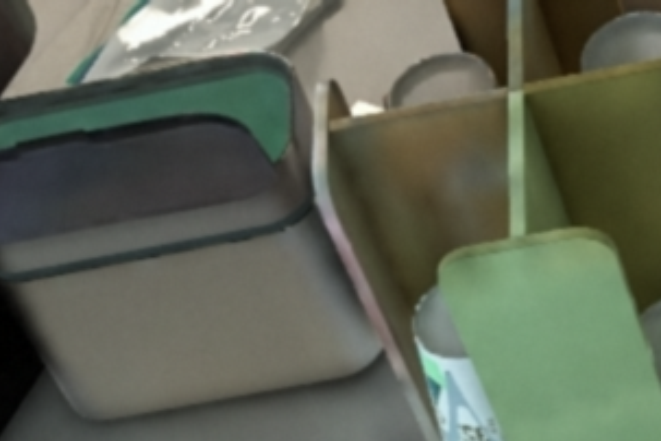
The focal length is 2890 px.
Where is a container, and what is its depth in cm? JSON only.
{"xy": [201, 260], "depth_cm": 194.8}
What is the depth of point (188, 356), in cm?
203.5
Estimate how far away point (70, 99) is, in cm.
197.3
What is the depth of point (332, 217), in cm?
154.1
